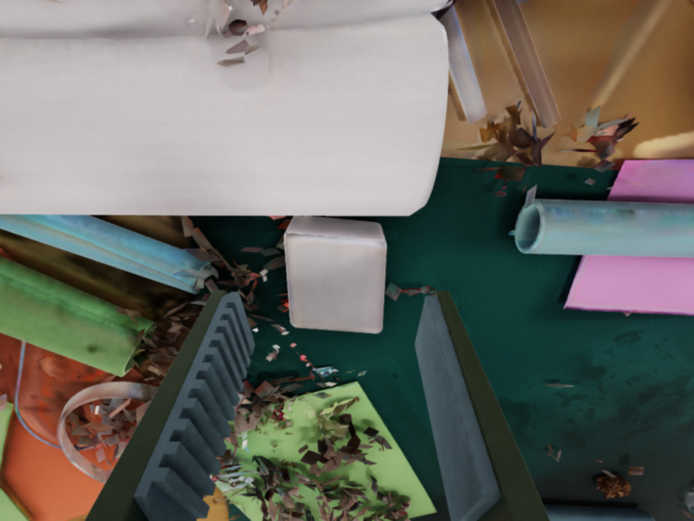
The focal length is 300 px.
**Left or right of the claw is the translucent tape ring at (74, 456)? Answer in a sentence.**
Compared with the jaws, the translucent tape ring at (74, 456) is off to the left.

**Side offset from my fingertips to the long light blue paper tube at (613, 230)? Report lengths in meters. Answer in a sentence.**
In the left-right direction, the long light blue paper tube at (613, 230) is displaced from the claw by 0.101 meters right.

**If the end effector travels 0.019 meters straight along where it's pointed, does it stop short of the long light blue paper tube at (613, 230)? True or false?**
true

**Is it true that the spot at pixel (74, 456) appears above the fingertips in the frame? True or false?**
False.

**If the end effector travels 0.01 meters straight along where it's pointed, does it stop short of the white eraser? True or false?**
true

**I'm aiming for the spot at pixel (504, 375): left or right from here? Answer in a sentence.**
In the photo, the spot at pixel (504, 375) is found to the right of the gripper.

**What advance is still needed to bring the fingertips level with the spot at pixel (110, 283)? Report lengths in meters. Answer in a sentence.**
The spot at pixel (110, 283) lies ahead of the gripper tips, along the gripper axis, by 0.048 meters.

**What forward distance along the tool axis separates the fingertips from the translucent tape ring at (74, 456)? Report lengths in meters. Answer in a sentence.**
Along the gripper's pointing direction, the translucent tape ring at (74, 456) lies ahead of the fingertips by 0.009 meters.

